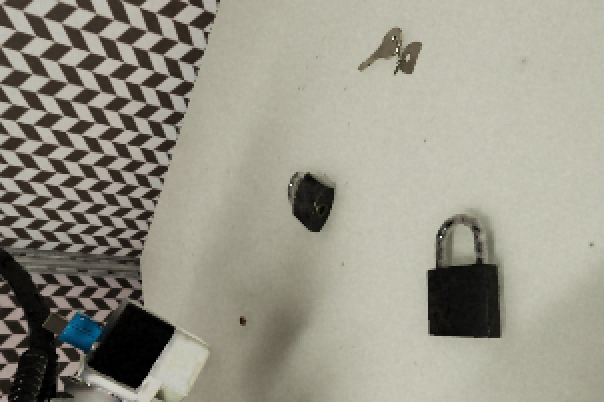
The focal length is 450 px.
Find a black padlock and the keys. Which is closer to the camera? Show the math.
Black padlock: pixel (463, 311), depth ≈ 18.1 cm
Keys: pixel (387, 45), depth ≈ 25.8 cm
Depths: 18.1 < 25.8
Closer to the camera: black padlock
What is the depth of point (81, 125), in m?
0.648
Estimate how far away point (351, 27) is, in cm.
29.6
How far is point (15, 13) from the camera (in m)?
0.531
